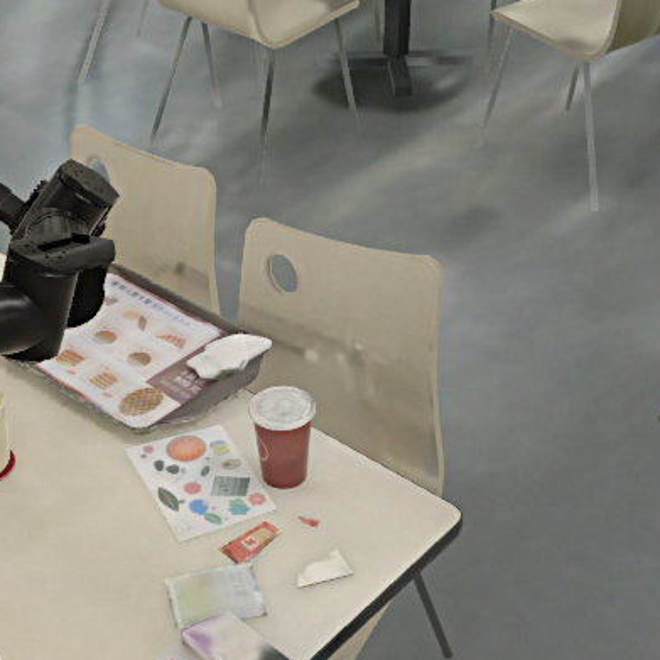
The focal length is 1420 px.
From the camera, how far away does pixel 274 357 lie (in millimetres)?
2429

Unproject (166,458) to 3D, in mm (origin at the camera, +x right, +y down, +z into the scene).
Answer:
(-233, 183, 2012)

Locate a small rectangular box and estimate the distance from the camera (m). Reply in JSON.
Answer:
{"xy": [221, 633], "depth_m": 1.710}

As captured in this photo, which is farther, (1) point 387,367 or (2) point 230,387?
(1) point 387,367

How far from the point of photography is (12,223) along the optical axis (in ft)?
6.045

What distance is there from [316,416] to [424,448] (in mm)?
203

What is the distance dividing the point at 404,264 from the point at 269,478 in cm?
47.4

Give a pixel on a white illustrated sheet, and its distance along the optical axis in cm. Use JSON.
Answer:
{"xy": [196, 502], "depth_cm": 193.6}

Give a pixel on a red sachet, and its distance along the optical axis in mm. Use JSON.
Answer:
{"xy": [255, 535], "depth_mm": 1874}

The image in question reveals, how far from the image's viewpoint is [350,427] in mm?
2445

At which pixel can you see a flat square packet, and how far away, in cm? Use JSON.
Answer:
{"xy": [196, 591], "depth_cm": 178.8}

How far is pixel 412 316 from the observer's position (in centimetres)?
227.4

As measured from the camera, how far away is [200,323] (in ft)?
7.488

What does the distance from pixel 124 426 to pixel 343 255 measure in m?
0.484

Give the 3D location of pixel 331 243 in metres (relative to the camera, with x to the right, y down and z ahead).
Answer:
(0.003, -0.139, 2.299)

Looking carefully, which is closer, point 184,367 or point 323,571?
point 323,571

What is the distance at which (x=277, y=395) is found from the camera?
1934 millimetres

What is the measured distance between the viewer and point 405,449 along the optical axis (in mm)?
2411

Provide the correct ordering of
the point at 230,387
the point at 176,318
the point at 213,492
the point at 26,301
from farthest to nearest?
1. the point at 176,318
2. the point at 230,387
3. the point at 213,492
4. the point at 26,301

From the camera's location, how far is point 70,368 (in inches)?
85.99

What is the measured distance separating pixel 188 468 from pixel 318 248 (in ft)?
1.607
